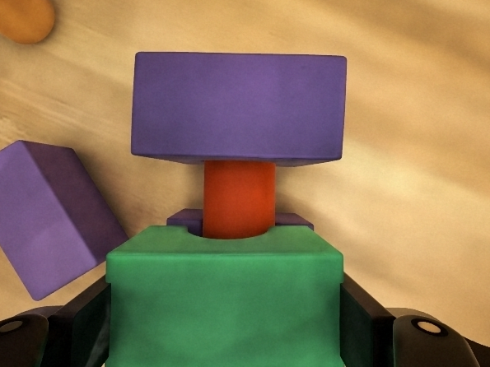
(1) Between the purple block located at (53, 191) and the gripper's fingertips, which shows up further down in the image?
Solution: The gripper's fingertips.
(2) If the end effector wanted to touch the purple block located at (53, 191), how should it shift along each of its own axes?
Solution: 0.091 meters to the left, 0.036 meters up, 0.019 meters forward.
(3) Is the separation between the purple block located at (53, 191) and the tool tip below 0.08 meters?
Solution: No.
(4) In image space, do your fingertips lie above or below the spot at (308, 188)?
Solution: Below.
